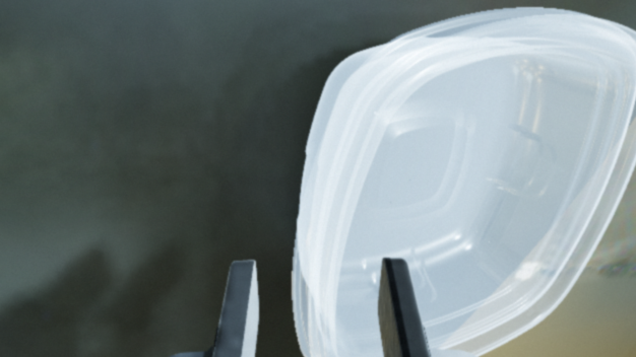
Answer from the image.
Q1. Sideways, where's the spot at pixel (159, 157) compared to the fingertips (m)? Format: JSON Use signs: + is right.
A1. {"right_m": -0.065}

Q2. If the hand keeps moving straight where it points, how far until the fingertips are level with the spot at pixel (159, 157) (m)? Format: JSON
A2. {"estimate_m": 0.083}

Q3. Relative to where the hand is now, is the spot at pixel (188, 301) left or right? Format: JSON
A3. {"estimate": "left"}

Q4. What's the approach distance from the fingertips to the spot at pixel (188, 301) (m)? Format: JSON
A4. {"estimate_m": 0.082}

